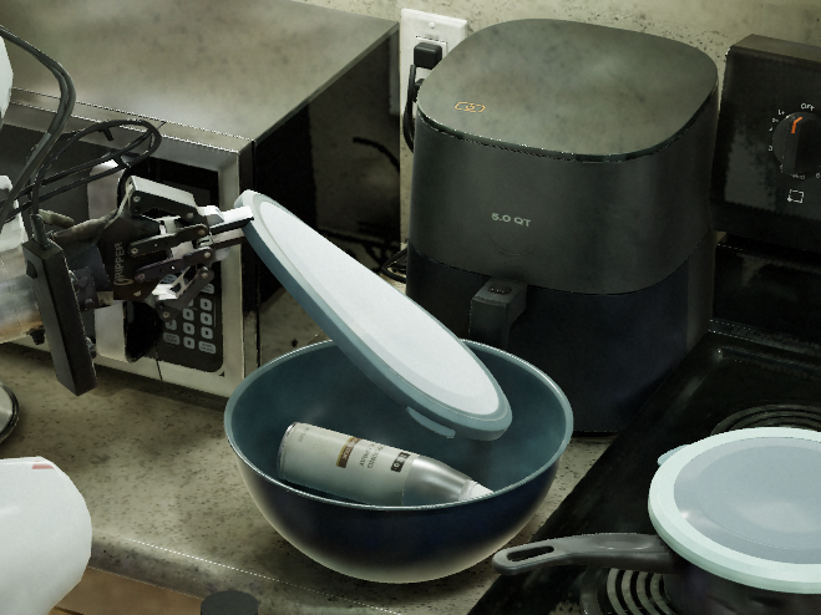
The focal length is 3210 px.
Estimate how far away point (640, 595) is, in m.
2.604
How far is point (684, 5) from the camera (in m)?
3.013
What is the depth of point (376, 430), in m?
2.866
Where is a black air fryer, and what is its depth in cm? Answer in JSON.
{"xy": [508, 182], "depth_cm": 284.0}
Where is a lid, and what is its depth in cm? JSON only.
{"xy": [437, 390], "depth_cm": 262.8}
